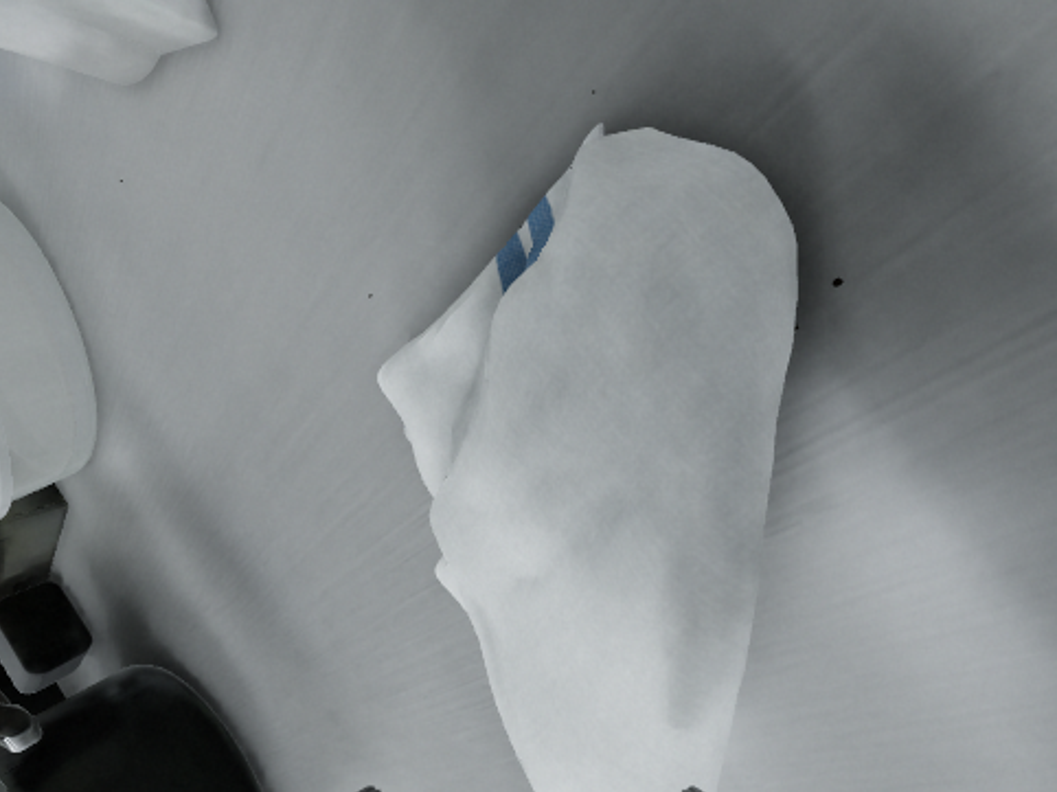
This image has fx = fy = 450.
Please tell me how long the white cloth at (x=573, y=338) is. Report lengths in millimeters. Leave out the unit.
155
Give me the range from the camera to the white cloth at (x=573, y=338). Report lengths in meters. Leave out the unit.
0.096
